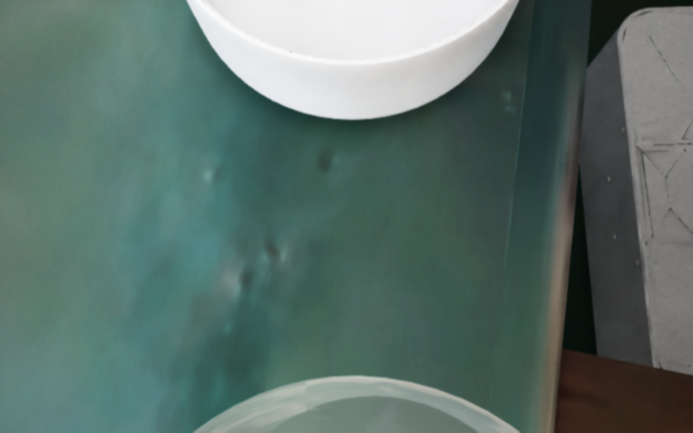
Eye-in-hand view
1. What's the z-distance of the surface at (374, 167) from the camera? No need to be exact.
34 cm
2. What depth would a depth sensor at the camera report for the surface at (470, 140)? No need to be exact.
34 cm
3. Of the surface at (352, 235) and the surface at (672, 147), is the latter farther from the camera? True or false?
True
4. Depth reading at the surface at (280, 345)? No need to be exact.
32 cm
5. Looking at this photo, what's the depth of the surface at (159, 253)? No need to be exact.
33 cm
